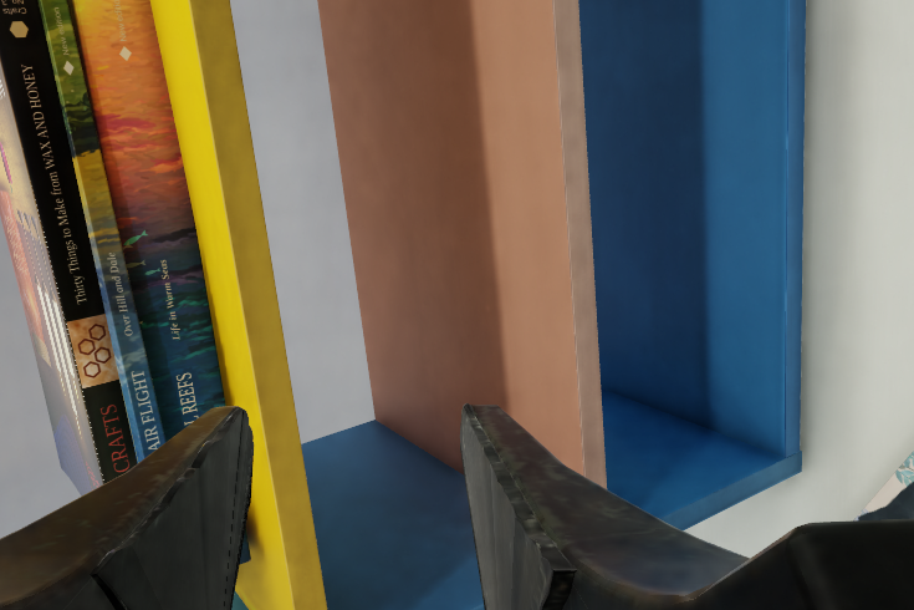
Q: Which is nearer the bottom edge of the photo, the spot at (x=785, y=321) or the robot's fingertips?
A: the robot's fingertips
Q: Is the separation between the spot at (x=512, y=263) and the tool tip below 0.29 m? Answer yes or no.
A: yes
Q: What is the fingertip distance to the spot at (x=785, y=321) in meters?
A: 0.328 m
